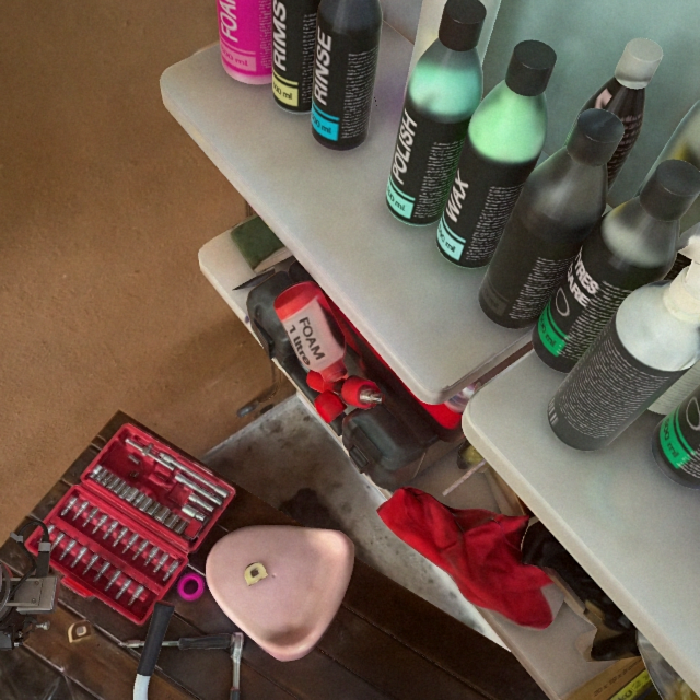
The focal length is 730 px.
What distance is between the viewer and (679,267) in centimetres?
63.0

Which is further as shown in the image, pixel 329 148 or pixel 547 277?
pixel 329 148

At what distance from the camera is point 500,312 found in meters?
0.686

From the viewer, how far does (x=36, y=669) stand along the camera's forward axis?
3.648 feet

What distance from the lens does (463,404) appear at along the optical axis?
2.494 feet

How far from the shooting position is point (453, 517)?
90.1cm

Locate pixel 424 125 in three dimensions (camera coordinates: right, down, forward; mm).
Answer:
(65, -196, 636)

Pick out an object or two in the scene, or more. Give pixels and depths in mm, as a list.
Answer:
- green bottle (491, 184): 626 mm
- red socket set case (116, 461): 1273 mm
- black bottle (333, 91): 730 mm
- pale pink seat (302, 621): 1111 mm
- spray bottle (637, 351): 496 mm

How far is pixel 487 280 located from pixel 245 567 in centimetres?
71.5

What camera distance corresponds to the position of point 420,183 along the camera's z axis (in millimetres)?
697

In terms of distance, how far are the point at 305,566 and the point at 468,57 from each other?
835mm

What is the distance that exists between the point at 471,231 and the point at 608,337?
201 millimetres

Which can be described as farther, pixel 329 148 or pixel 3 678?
pixel 3 678

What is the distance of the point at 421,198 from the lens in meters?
0.715

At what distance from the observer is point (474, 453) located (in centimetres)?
93.9

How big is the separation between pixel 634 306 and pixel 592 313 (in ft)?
0.326

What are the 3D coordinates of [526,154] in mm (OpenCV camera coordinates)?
(145, -160, 597)

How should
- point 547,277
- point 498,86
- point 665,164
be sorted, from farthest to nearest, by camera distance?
point 547,277 → point 498,86 → point 665,164
